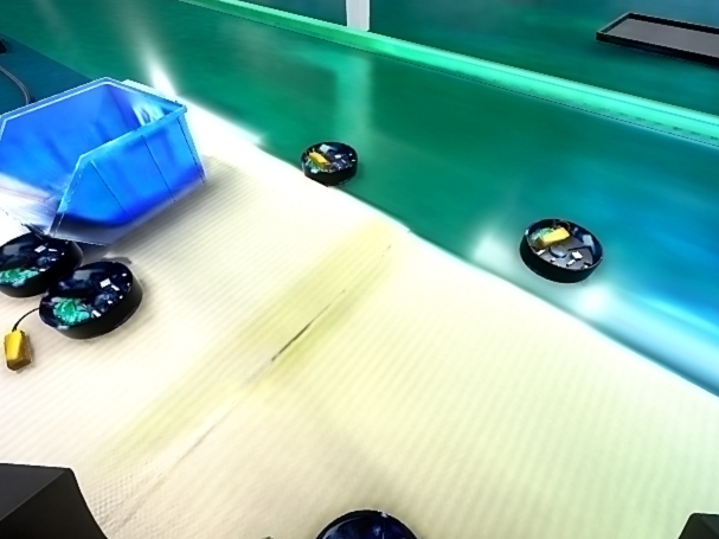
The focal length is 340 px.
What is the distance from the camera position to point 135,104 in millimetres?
325

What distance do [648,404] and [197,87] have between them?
612 millimetres

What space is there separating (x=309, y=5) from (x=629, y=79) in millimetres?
660

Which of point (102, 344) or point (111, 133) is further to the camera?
point (111, 133)

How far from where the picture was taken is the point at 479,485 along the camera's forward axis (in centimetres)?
17.0

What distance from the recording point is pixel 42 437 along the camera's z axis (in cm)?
19.0

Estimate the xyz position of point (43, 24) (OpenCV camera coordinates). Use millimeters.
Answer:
(-641, -497, 713)

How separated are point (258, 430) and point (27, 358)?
157 millimetres

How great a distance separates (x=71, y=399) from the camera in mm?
203

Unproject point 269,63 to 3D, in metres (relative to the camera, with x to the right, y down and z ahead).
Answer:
(-0.145, -0.332, 0.560)

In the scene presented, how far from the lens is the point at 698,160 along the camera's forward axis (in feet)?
1.191

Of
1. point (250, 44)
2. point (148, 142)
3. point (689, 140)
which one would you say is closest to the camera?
point (148, 142)

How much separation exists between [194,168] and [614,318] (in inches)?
14.45

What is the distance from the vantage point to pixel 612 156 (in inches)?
14.56

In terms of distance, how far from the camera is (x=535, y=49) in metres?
0.582

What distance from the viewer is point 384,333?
228 mm

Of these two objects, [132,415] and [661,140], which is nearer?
[132,415]
